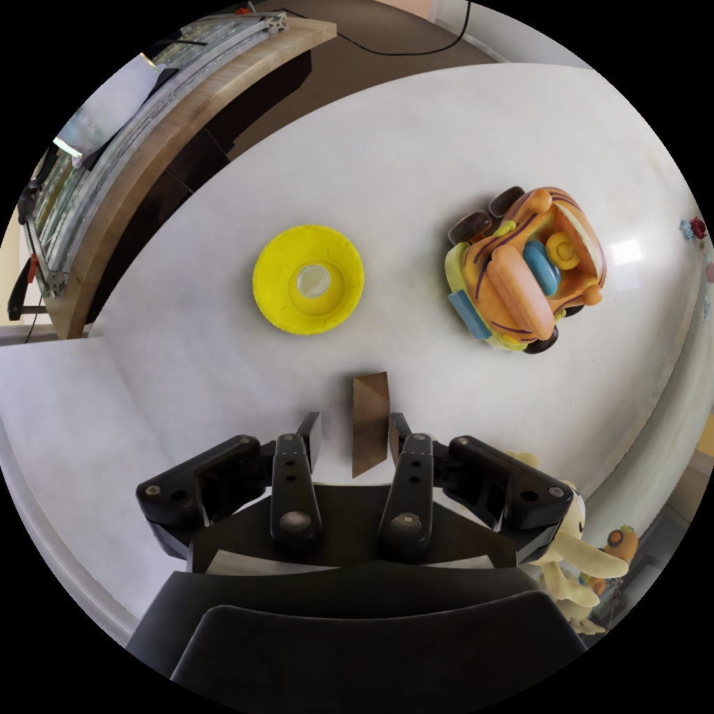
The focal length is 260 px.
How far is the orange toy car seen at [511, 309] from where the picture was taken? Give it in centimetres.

~10.9 centimetres

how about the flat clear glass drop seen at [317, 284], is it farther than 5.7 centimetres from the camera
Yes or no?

yes

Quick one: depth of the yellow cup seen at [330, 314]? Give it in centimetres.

~15.6 centimetres

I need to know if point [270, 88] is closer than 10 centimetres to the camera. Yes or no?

no

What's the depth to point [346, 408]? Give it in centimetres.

~16.5 centimetres

